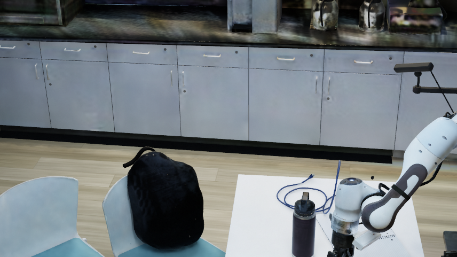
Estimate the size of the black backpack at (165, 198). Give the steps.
Real size ≈ 44.4 cm
Opposite edges: (157, 151), (174, 248)
Apparent size = sqrt((174 - 157)^2 + (248 - 151)^2) = 98 px
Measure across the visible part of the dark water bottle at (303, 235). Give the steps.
Real size ≈ 8.5 cm
Opposite edges: (292, 235), (314, 236)
Apparent size = sqrt((314 - 292)^2 + (236 - 235)^2) = 22 px
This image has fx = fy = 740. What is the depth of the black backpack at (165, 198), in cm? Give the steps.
Distance = focal length * real size / apparent size = 740 * 44.4 / 98 = 335.3 cm
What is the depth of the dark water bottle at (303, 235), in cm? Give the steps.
Distance = focal length * real size / apparent size = 740 * 8.5 / 22 = 285.9 cm
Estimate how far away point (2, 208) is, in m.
3.219
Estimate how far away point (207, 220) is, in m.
4.277
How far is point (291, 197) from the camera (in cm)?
320.1
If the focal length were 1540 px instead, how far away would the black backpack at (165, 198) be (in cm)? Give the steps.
Distance = focal length * real size / apparent size = 1540 * 44.4 / 98 = 697.7 cm
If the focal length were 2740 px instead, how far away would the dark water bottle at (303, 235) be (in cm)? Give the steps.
Distance = focal length * real size / apparent size = 2740 * 8.5 / 22 = 1058.6 cm
